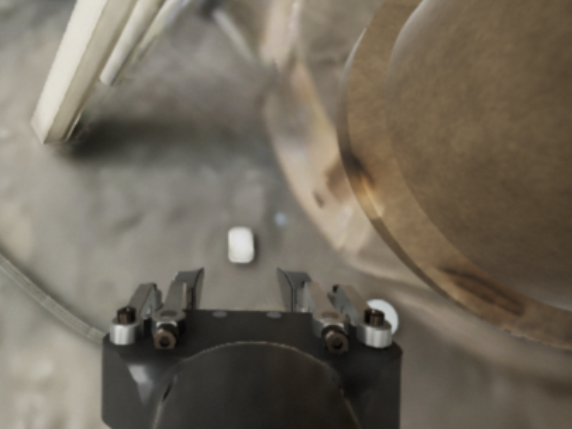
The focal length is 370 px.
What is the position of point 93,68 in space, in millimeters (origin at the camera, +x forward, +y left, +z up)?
(209, 122, 92)

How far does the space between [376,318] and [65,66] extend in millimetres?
223

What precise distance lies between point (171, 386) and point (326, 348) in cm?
4.7

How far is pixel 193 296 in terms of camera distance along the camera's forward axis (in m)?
0.175

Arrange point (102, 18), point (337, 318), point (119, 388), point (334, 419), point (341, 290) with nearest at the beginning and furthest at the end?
1. point (334, 419)
2. point (119, 388)
3. point (337, 318)
4. point (341, 290)
5. point (102, 18)

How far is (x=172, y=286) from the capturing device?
14.6 cm

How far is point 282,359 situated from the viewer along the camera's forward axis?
87mm

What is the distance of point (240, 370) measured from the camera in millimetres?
81

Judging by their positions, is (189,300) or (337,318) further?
(189,300)

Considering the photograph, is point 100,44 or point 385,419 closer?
point 385,419

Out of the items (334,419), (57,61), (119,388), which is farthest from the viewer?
(57,61)

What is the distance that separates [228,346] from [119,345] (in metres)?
0.041

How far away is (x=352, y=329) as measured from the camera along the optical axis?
5.34 inches

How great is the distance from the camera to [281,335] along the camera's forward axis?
0.126 meters

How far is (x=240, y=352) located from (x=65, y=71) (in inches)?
8.45

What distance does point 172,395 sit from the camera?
0.084m

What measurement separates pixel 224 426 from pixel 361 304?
0.083 metres

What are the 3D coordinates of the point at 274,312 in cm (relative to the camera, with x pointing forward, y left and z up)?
(14.4, 0.6, -3.6)

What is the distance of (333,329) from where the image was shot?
0.118 meters

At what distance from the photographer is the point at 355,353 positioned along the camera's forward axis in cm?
11.9

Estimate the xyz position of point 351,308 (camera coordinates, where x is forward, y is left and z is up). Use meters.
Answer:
(0.140, -0.021, -0.032)

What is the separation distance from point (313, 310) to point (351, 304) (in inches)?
0.52

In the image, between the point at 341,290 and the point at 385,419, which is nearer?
the point at 385,419
